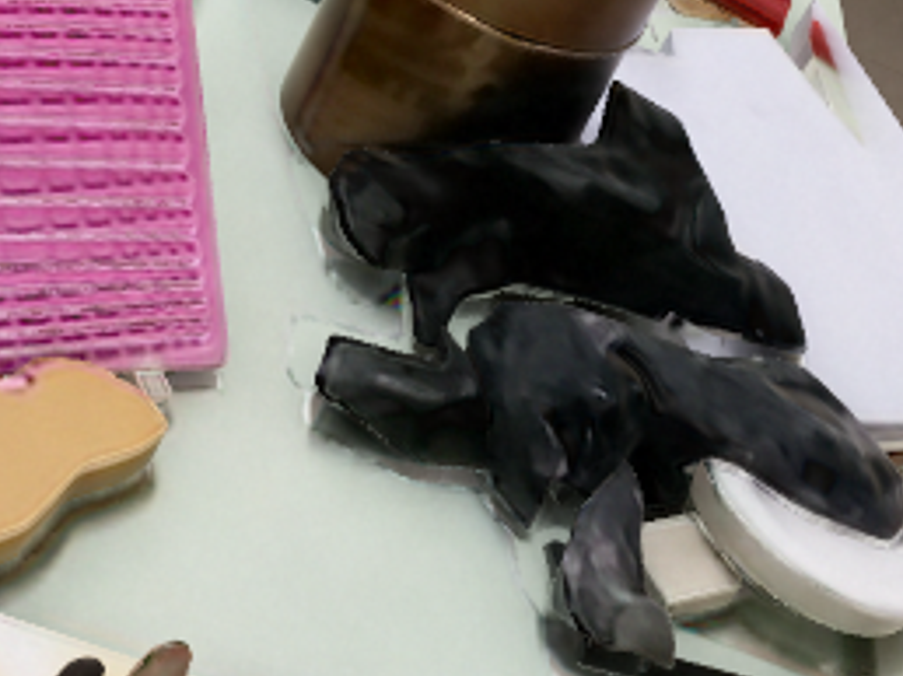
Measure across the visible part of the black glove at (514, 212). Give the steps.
True size ≈ 11.3 cm
Edge pixels: (329, 209), (727, 217)
Apparent size = √((727 - 329)² + (217 - 209)²) = 398 px
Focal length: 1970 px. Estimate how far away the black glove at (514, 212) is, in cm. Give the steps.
Distance = focal length × true size / apparent size = 1970 × 11.3 / 398 = 55.9 cm
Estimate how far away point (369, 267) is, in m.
0.532
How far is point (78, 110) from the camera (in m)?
0.451
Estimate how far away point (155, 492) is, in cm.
43.6
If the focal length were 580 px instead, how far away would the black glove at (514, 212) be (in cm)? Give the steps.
Distance = focal length × true size / apparent size = 580 × 11.3 / 398 = 16.5 cm
